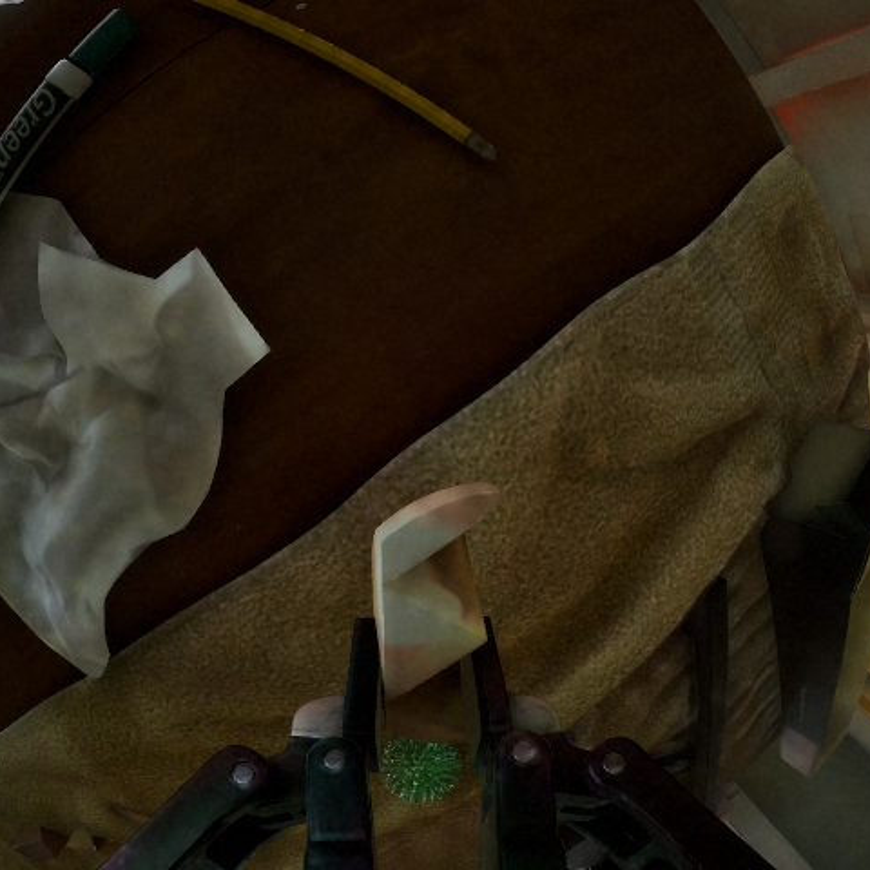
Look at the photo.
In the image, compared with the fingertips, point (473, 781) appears lower.
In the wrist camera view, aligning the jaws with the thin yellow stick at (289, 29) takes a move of 1.9 inches to the left and 7.5 inches up.
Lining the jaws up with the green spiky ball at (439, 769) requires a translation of 0.5 inches to the right and 4.1 inches down.
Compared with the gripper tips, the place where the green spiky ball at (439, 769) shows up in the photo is lower.
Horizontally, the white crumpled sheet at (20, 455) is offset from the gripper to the left.
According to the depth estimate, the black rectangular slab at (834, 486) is 6.9 inches from the camera.
